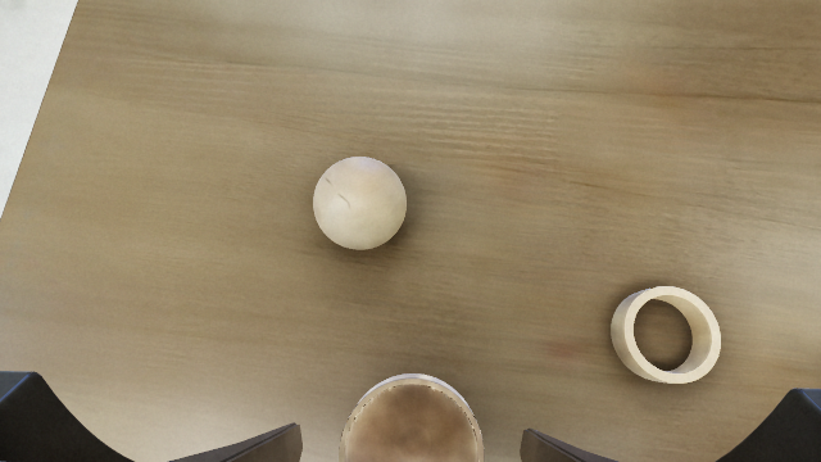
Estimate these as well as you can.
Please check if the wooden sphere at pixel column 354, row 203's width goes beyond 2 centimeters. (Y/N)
Y
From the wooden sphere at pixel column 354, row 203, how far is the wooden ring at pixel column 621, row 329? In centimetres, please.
It comes to 12.6 centimeters.
